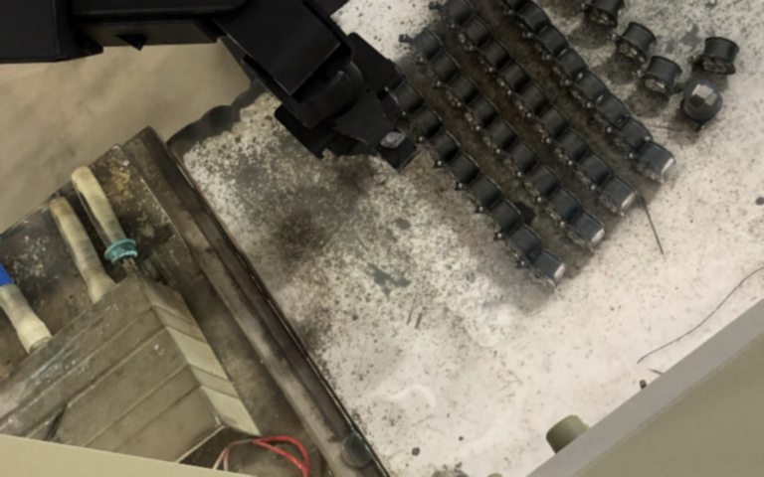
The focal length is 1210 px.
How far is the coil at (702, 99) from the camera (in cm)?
104.1
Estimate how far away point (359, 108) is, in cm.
100.7
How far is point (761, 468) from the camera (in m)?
0.601
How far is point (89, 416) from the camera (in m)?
1.062
